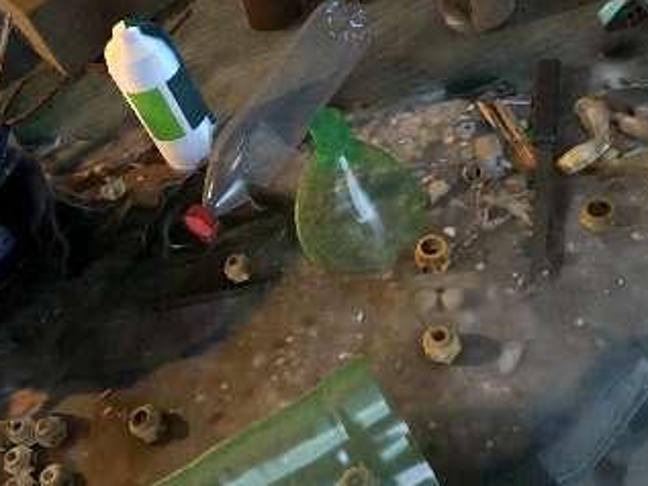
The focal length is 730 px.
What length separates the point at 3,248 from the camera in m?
0.571

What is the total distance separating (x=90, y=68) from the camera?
0.852m

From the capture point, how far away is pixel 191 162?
0.697m

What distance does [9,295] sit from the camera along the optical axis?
0.602 meters

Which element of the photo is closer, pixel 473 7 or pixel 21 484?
pixel 21 484

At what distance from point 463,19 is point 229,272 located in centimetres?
34.6

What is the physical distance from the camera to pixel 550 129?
0.598 metres

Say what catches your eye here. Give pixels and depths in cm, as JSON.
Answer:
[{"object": "dark handled knife", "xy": [542, 103], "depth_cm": 61.8}]

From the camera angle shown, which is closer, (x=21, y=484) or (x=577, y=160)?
(x=21, y=484)

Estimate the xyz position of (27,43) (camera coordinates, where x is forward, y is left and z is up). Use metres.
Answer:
(0.915, 0.375, 0.252)

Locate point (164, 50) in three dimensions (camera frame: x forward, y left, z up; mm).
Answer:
(614, 135, 164)

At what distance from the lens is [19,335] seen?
0.621 metres

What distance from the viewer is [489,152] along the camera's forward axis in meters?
0.606

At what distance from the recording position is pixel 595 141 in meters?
0.582

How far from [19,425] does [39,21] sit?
0.456 meters

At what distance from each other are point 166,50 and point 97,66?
26.7 cm

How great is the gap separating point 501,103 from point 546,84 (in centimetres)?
4.1
